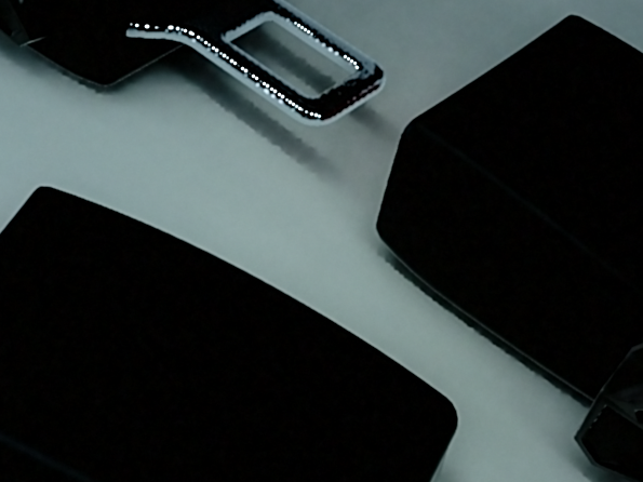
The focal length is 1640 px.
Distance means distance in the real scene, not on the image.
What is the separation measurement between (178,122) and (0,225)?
43 millimetres

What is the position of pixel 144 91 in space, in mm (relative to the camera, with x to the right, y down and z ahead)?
(-34, -29, 317)

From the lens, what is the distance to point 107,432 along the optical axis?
0.715 ft

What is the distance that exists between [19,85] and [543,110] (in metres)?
0.103

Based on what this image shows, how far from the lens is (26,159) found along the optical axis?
300 mm

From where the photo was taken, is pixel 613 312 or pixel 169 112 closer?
pixel 613 312

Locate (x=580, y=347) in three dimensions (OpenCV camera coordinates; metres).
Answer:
(0.042, 0.017, 0.263)

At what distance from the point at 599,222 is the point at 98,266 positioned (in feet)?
0.259

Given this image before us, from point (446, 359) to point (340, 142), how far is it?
0.056 m

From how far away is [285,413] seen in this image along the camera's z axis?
227 mm

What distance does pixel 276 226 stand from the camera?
0.294 m

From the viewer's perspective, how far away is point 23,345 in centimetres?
22.5

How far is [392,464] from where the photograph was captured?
22.7 centimetres

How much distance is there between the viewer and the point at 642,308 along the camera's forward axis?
251mm

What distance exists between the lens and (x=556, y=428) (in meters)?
0.268

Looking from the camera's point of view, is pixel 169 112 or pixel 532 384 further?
pixel 169 112

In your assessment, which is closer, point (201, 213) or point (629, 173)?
point (629, 173)
